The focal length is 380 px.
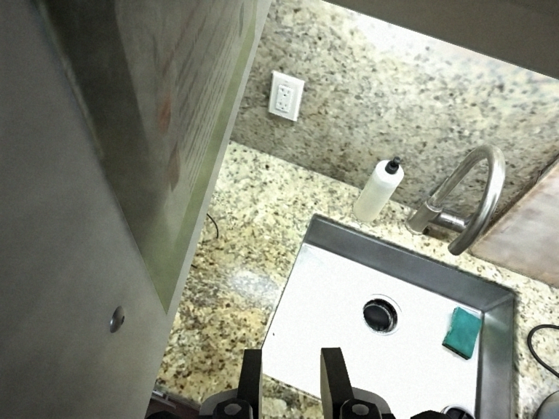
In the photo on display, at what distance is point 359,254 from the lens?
102.3 cm

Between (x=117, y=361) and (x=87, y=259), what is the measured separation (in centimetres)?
5.1

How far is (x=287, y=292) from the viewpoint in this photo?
990mm

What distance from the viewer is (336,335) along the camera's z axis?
955 millimetres

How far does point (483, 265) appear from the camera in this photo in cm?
92.8

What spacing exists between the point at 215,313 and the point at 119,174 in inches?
28.83

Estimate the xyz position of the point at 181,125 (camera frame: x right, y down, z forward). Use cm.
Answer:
(-3.5, -3.0, 13.7)

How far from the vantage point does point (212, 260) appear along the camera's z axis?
843mm

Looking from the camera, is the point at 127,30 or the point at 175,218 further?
the point at 175,218

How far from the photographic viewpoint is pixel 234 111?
0.263 meters

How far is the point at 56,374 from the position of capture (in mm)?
81

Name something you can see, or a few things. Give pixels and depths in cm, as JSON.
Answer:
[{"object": "white soap bottle", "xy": [386, 185], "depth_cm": 81.4}, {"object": "black power cord", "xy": [533, 354], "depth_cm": 80.8}, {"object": "green sponge", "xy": [455, 340], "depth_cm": 95.7}, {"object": "faucet", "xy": [423, 216], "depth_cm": 89.3}]

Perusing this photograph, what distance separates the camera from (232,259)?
85.1 cm

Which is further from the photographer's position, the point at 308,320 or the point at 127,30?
the point at 308,320

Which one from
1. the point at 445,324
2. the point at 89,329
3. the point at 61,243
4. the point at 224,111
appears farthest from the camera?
the point at 445,324

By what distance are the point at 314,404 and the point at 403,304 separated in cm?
41.8

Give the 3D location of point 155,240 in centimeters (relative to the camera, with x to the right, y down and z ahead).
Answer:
(-4.3, 1.1, 13.3)

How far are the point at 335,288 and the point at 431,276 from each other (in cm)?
25.1
